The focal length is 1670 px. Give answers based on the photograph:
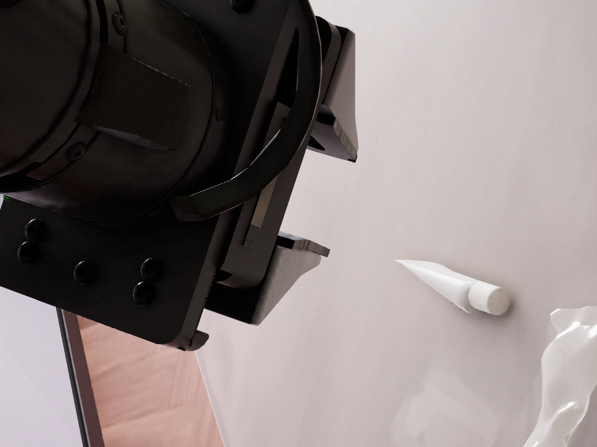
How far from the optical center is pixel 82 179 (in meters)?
0.37

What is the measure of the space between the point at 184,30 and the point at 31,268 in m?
0.08

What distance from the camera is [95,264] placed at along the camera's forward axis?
1.354 feet

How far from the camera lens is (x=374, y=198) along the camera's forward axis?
25.94 inches

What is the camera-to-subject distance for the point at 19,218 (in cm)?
42.7

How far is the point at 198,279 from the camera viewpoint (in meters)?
0.40

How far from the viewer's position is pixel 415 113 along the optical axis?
2.127 feet

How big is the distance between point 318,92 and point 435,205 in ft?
0.79

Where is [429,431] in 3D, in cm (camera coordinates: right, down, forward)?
(4.5, 7.1, 57.0)

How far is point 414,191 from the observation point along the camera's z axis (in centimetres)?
63.0

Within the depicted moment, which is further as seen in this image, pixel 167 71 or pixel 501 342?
pixel 501 342

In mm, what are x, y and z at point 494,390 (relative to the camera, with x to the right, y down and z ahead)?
(63, 54, 541)

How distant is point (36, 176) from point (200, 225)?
2.03 inches

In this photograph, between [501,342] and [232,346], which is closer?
[501,342]

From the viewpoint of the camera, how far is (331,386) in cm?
64.5

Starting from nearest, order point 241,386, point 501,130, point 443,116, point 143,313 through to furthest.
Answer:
point 143,313 → point 501,130 → point 443,116 → point 241,386

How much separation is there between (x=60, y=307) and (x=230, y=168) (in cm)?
5.7
